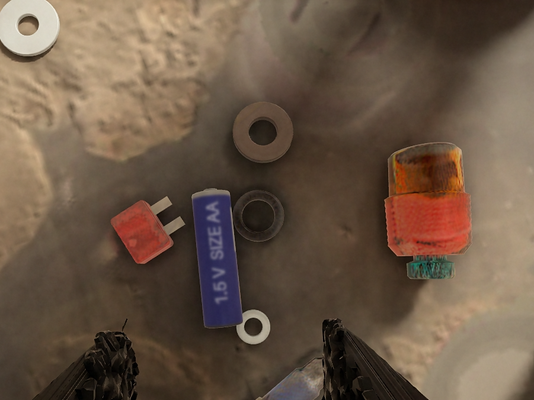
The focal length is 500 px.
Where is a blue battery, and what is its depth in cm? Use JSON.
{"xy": [205, 212], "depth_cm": 18.9}
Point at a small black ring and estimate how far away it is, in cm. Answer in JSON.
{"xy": [259, 236], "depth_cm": 19.8}
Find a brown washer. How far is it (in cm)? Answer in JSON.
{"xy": [275, 118], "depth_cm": 20.2}
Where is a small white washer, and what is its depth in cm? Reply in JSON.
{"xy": [249, 338], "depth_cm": 19.7}
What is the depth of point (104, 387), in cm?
8.2
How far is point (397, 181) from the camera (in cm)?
18.5
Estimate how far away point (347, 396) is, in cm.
8.1
